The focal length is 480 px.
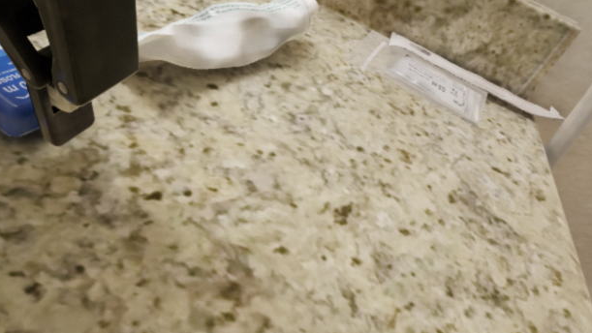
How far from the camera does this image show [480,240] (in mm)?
271

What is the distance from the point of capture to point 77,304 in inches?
6.67

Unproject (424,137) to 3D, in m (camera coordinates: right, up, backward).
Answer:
(0.091, 0.020, -0.335)

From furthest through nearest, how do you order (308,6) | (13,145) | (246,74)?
(308,6) > (246,74) > (13,145)

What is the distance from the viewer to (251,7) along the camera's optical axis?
31.1 cm

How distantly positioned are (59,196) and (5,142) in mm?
37

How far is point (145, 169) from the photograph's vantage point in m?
0.23

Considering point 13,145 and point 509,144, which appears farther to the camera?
point 509,144

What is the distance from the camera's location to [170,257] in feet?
0.64

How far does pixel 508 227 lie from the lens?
0.29 m

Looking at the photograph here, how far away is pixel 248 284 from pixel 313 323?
31mm

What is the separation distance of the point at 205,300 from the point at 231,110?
12.7cm

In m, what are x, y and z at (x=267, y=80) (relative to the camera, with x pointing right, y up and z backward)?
(-0.018, 0.057, -0.319)

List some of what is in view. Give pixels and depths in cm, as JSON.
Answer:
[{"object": "crumpled white toothpaste tube", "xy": [237, 36], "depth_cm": 29.9}, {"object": "long white sachet", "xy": [397, 39], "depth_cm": 42.6}, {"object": "clear plastic packet", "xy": [386, 61], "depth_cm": 39.9}]

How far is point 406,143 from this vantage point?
1.052ft

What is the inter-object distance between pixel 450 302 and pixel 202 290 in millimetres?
119

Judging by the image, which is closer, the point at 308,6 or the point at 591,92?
the point at 308,6

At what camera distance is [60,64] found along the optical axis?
15.3cm
